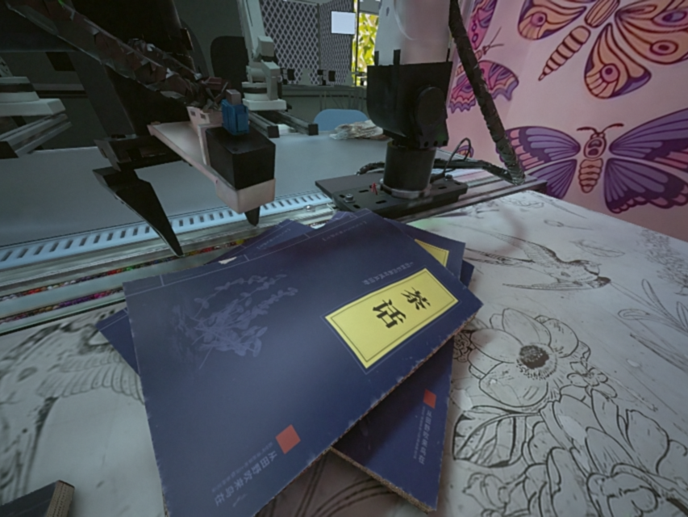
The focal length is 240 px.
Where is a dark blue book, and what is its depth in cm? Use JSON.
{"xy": [266, 410], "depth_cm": 9.3}
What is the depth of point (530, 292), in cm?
21.7
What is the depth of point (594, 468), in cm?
11.8
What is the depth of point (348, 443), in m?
0.10
